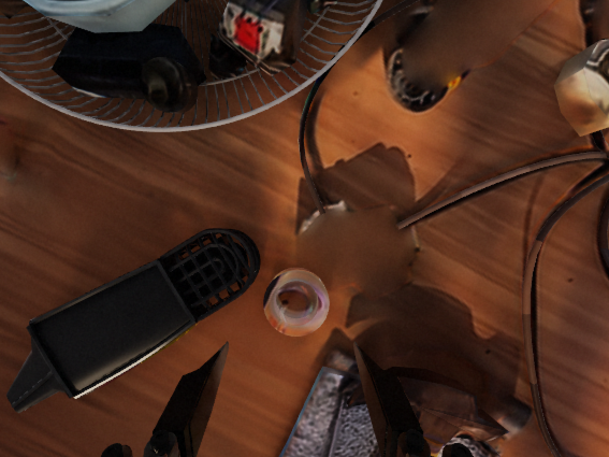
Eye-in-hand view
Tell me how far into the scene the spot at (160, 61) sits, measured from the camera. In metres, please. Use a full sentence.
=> The camera is separated from the spot at (160, 61) by 0.19 m.
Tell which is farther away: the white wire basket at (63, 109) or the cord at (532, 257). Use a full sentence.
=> Of the white wire basket at (63, 109) and the cord at (532, 257), the more remote from the camera is the cord.
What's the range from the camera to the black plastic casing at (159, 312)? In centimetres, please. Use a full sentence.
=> Measured from the camera, the black plastic casing at (159, 312) is 19 cm away.
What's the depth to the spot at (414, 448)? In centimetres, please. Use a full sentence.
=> From the viewpoint of this photo, the spot at (414, 448) is 9 cm away.
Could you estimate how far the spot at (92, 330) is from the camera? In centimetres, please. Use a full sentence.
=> The spot at (92, 330) has a depth from the camera of 19 cm.
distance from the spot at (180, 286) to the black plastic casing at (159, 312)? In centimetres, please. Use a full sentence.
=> Going straight from the spot at (180, 286) to the black plastic casing at (159, 312) covers 2 cm.
